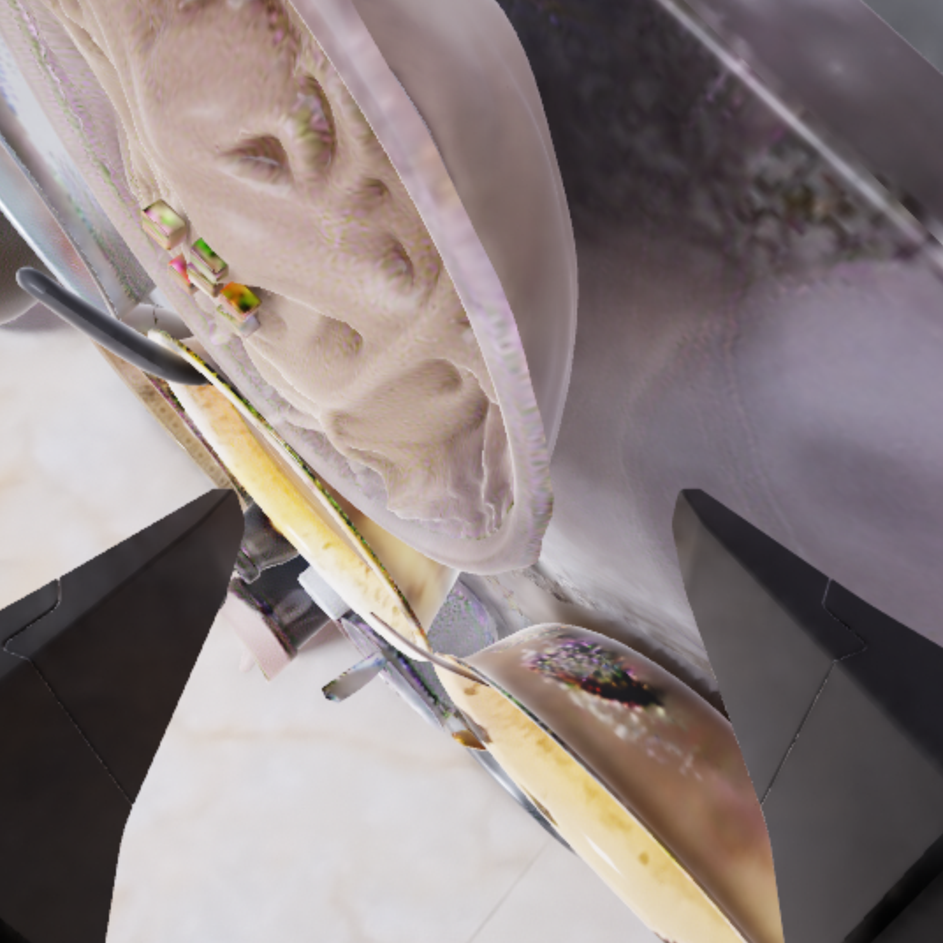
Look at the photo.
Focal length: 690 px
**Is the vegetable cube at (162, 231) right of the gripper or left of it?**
Left

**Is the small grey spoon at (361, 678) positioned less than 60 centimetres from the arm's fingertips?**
Yes

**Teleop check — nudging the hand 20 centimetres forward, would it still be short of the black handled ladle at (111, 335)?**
No

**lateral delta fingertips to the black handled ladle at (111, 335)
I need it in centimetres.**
14.5 centimetres left

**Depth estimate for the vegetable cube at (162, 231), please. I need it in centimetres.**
Approximately 15.1 centimetres

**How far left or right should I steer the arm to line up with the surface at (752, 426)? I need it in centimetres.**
7.3 centimetres right

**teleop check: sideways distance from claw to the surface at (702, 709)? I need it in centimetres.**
9.3 centimetres right

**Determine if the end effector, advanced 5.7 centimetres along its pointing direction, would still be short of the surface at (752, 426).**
No

